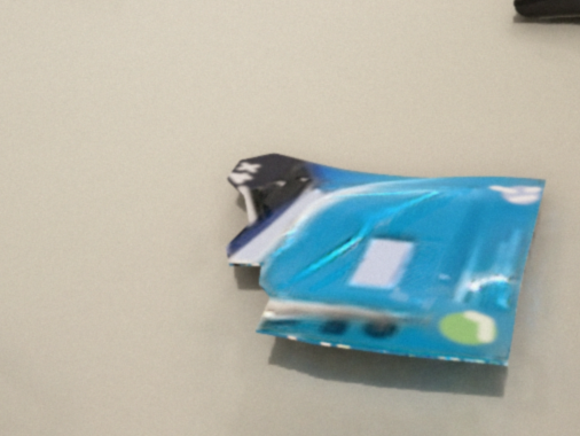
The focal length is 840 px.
### Distance from camera to the blue packet seen at [350, 243]: does it exceed 400 millimeters? Reply YES or NO.
NO

### Distance from camera to the point at [145, 38]: does it exceed 160 millimeters? Reply YES or NO.
YES

### Distance from camera to the point at [557, 34]: does it exceed 560 millimeters? Reply YES or NO.
NO

### Distance from camera to the point at [200, 195]: does it exceed 150 millimeters? Reply YES or NO.
YES

### Distance from camera to the point at [389, 199]: does it exceed 600 millimeters? Reply YES or NO.
NO

